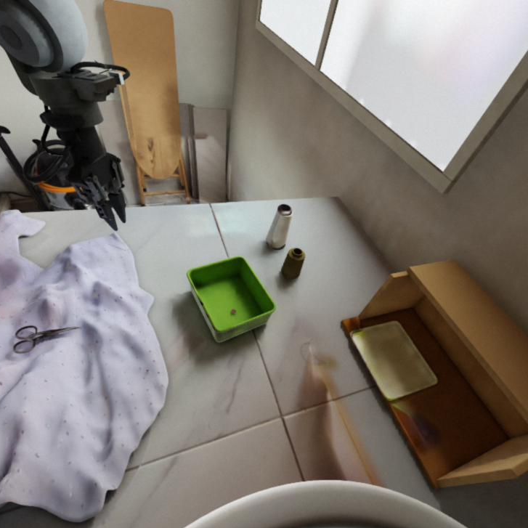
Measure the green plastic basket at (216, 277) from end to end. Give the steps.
Actual size ~ 15.3 cm
Edges: (215, 261), (249, 330)
Apparent size = sqrt((249 - 215)**2 + (330 - 261)**2) = 77 px
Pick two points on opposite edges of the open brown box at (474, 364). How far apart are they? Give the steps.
Actual size ~ 24.5 cm
Edges: (389, 411), (527, 335)
Apparent size = sqrt((527 - 389)**2 + (411 - 335)**2) = 158 px
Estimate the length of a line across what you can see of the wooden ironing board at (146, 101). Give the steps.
Actual size ~ 29.6 cm
Edges: (122, 106), (177, 96)
Apparent size = sqrt((177 - 122)**2 + (106 - 96)**2) = 56 px
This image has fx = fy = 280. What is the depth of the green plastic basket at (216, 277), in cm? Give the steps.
Distance from the camera = focal length * actual size / apparent size = 280 * 15.3 / 77 = 55.6 cm
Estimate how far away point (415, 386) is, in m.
0.521
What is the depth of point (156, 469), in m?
0.384
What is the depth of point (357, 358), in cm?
55.1
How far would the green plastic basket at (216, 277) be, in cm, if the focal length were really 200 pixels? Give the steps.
Distance from the camera = focal length * actual size / apparent size = 200 * 15.3 / 77 = 39.7 cm
